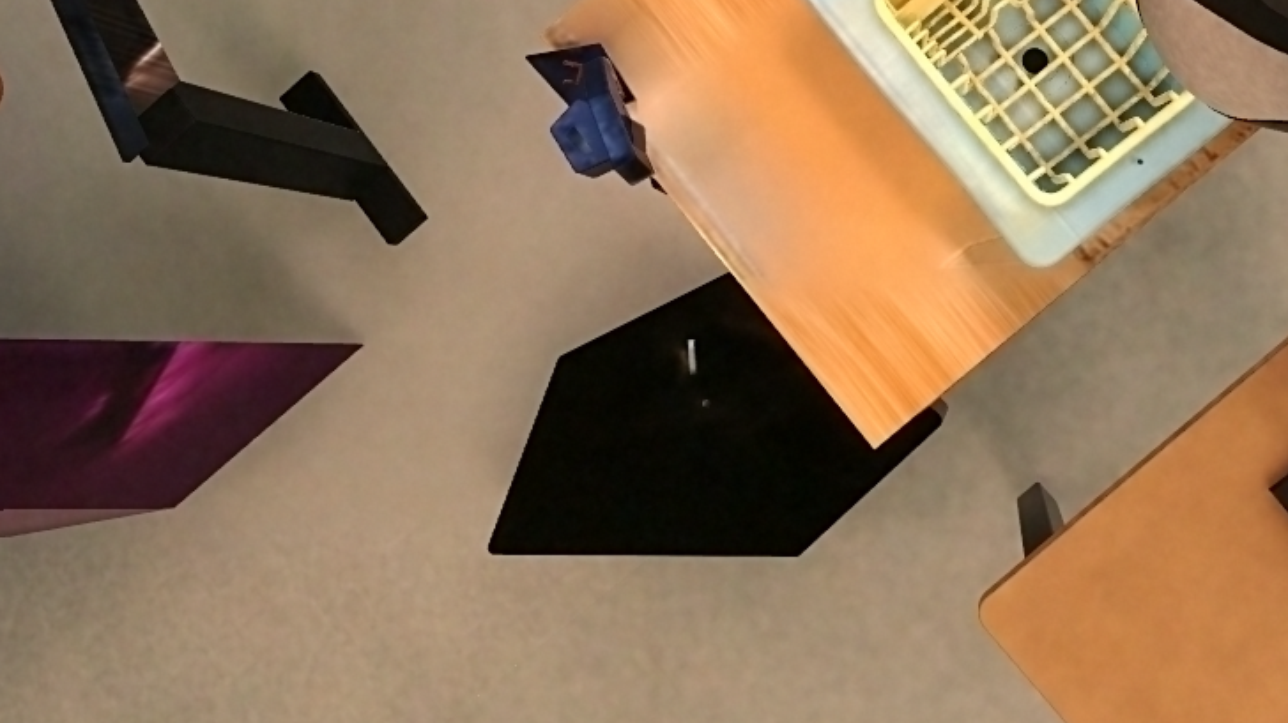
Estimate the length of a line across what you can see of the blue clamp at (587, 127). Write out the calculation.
Physical span ≈ 5.5 cm
Opposite edges: (554, 139), (629, 113)
Span in the image = √((629 - 554)² + (139 - 113)²) = 79 px
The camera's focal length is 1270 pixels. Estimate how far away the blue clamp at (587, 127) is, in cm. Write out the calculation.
Distance = focal length · physical span / span in the image = 1270 · 5.5 / 79 = 88.4 cm
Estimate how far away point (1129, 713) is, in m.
0.872
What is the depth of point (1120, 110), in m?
0.828
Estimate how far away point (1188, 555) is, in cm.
87.0
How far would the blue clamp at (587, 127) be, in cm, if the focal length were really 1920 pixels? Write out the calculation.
Distance = focal length · physical span / span in the image = 1920 · 5.5 / 79 = 133.7 cm
